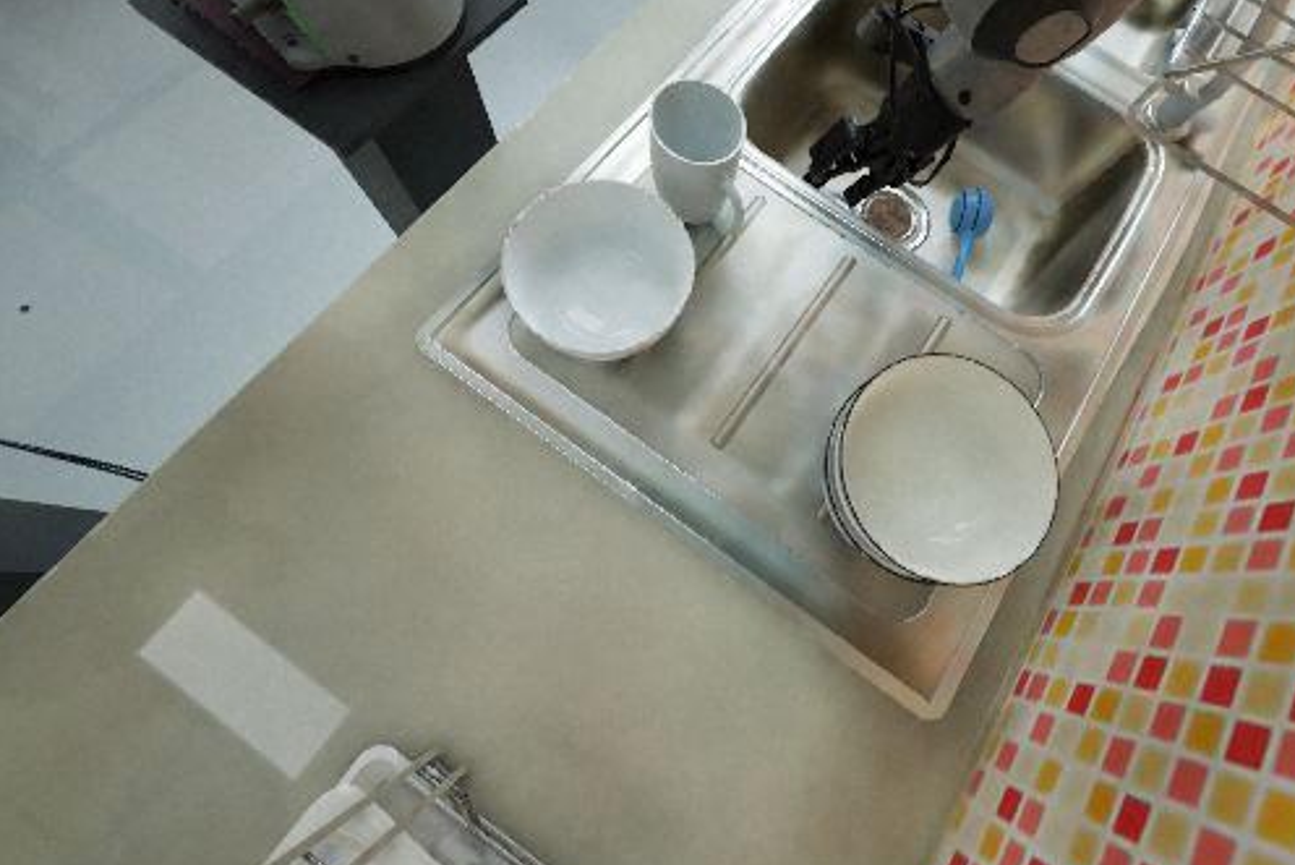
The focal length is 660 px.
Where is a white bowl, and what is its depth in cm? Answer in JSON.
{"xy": [959, 453], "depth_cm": 50.8}
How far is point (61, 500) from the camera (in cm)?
114.5
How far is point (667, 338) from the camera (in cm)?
55.5
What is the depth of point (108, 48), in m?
1.436
